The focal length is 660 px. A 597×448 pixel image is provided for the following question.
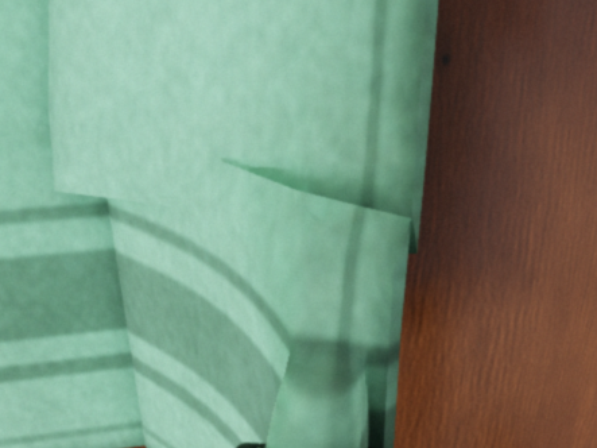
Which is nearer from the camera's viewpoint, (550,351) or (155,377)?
(155,377)

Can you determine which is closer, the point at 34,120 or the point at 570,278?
the point at 34,120

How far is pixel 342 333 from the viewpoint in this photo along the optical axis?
0.287ft

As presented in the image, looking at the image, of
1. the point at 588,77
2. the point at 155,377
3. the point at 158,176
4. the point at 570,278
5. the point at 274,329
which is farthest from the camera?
the point at 570,278

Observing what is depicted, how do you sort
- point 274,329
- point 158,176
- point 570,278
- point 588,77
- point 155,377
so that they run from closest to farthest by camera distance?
1. point 274,329
2. point 158,176
3. point 155,377
4. point 588,77
5. point 570,278

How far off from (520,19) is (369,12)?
7.6 centimetres

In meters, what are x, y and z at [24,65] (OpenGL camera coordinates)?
(-0.052, 0.030, -0.129)

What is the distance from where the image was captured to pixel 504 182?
17.3 centimetres

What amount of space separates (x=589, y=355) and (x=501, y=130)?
0.283 ft

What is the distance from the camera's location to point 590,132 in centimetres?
17.3

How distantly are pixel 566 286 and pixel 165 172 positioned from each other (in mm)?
130

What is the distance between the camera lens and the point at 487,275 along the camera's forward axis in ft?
0.600

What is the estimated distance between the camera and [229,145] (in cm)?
10.9

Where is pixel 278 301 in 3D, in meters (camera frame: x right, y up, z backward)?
(-0.003, -0.011, -0.093)

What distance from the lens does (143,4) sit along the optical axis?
116mm

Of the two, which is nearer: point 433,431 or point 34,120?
point 34,120

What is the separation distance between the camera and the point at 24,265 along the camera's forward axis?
14.1 cm

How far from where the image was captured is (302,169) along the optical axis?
10.0 centimetres

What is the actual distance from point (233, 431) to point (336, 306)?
0.166 feet

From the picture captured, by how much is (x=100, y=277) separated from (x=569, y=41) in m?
0.125

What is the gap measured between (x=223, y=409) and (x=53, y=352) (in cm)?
4.7

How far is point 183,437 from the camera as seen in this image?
0.147 meters

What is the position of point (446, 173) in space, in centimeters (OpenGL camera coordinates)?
(3.8, 1.3, -16.8)
